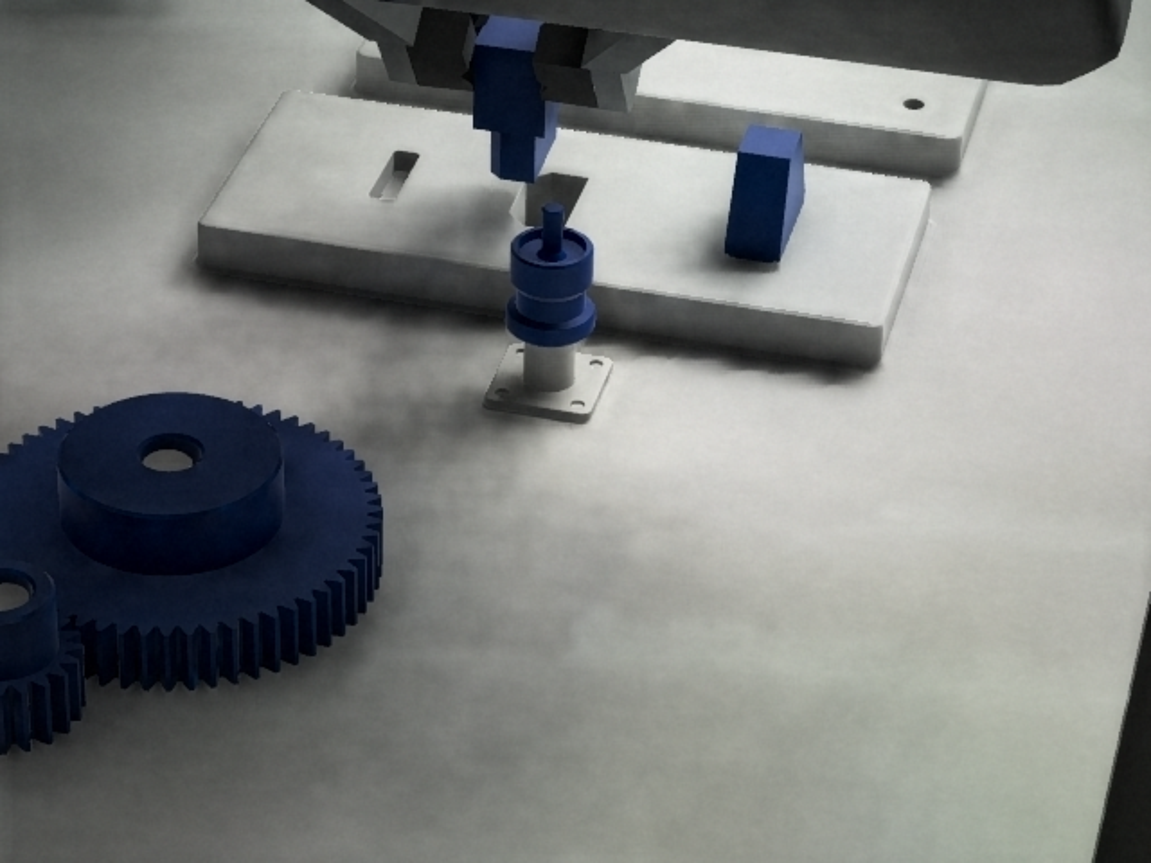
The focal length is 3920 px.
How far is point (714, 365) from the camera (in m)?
0.638
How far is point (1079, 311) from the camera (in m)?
0.655
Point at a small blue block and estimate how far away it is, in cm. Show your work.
Position in the image: (768, 160)
Opposite edges: (758, 260), (777, 127)
Size in pixels = sqrt((777 - 758)^2 + (260 - 127)^2) = 134 px
True size: about 2.3 cm
Depth = focal length * true size / size in pixels = 3920 * 2.3 / 134 = 67.3 cm
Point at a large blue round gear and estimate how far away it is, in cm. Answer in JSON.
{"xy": [238, 556], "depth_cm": 57.1}
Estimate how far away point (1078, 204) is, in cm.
68.4
